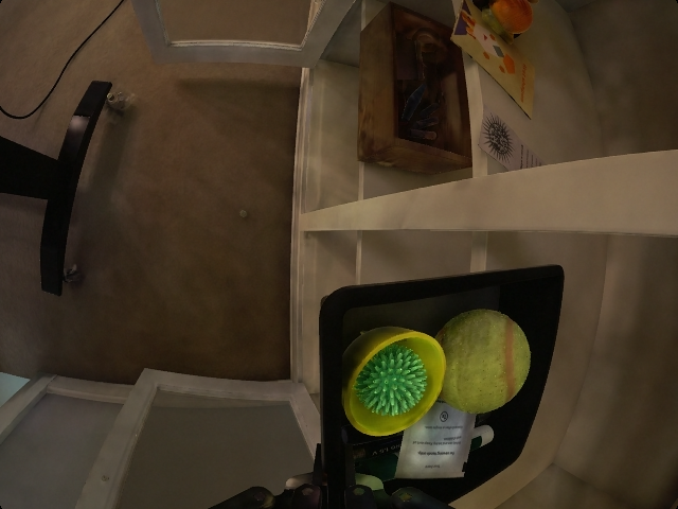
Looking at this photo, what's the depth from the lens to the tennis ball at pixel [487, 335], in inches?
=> Approximately 5.2 inches
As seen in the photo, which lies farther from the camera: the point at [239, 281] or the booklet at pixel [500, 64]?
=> The point at [239, 281]
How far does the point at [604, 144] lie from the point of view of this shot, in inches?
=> Approximately 14.7 inches
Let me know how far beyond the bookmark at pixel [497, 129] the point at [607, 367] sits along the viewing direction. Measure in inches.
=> Approximately 4.7 inches
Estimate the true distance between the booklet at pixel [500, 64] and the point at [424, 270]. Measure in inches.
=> Approximately 16.1 inches
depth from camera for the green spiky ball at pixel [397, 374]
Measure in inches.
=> Approximately 5.1 inches
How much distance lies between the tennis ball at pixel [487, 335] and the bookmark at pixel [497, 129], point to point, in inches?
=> Approximately 8.6 inches
